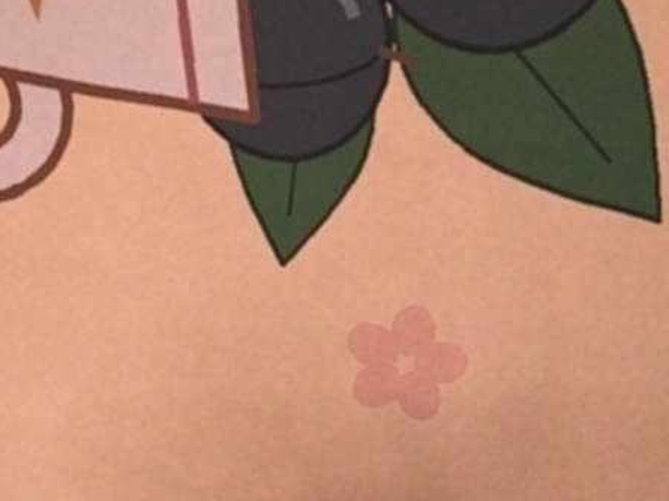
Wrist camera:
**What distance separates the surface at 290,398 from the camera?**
Its depth is about 98 mm.

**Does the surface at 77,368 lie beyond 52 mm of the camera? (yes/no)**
Yes.

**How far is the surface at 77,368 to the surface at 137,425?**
Around 12 mm.

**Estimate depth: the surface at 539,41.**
The camera is 97 mm from the surface at 539,41.

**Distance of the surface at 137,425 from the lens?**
It's 98 mm away.

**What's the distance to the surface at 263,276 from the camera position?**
Estimated at 97 mm.

